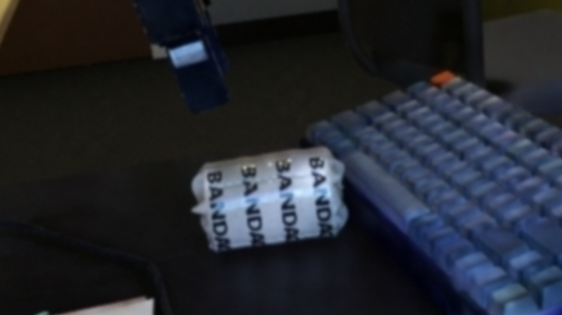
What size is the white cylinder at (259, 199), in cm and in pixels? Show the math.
True size ≈ 8.4 cm
Edge pixels: (192, 209), (341, 189)
Size in the image = √((341 − 192)² + (209 − 189)²) = 150 px
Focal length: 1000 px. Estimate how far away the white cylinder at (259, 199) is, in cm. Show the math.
Depth = focal length × true size ÷ size in the image = 1000 × 8.4 ÷ 150 = 56.0 cm
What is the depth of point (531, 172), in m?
0.54
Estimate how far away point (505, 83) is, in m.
1.69
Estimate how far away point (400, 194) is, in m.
0.55
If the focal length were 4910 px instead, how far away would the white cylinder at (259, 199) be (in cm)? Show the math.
Depth = focal length × true size ÷ size in the image = 4910 × 8.4 ÷ 150 = 275.0 cm
